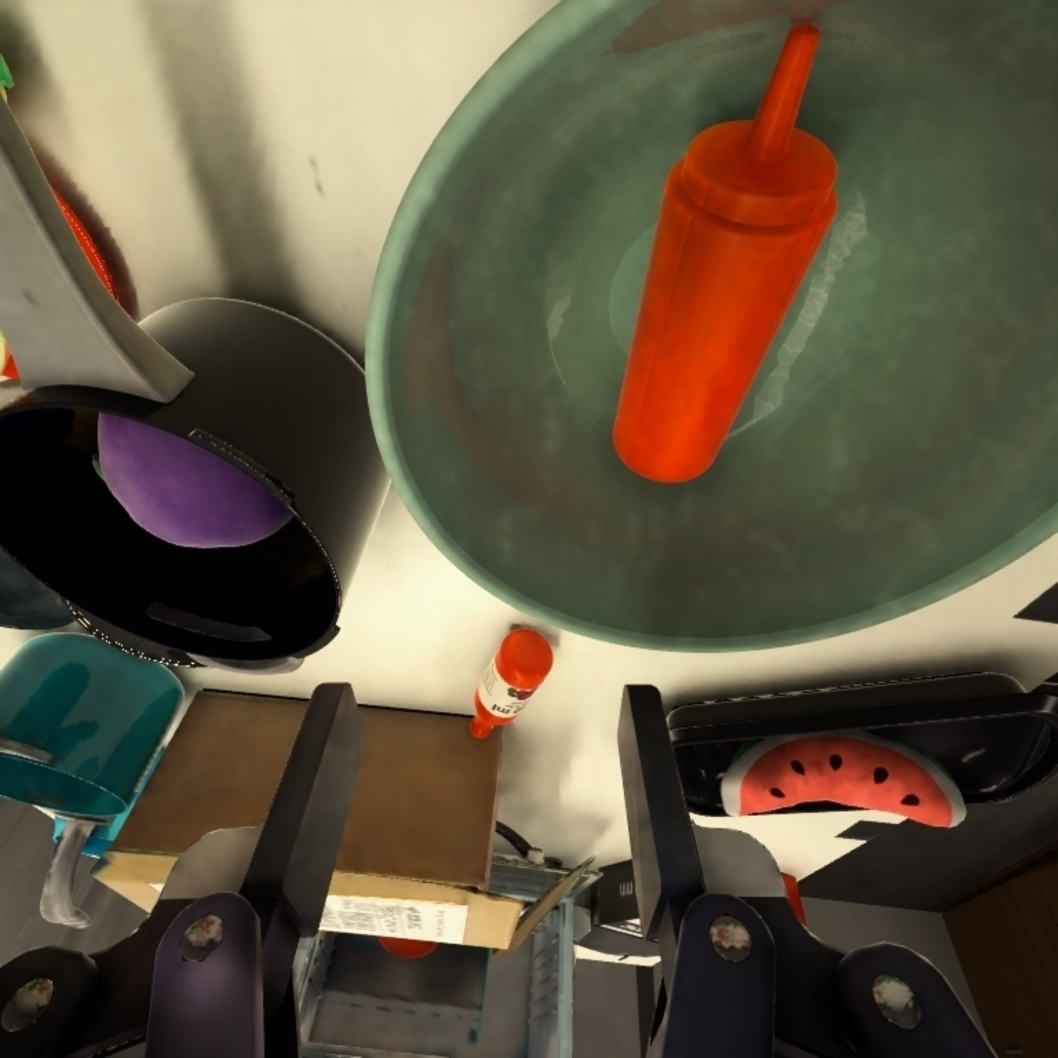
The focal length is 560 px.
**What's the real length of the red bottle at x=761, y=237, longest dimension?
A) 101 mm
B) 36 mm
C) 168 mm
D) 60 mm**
A

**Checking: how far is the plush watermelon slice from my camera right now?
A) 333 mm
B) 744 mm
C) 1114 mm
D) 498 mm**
A

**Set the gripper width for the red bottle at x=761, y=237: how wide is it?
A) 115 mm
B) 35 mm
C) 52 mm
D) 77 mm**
B

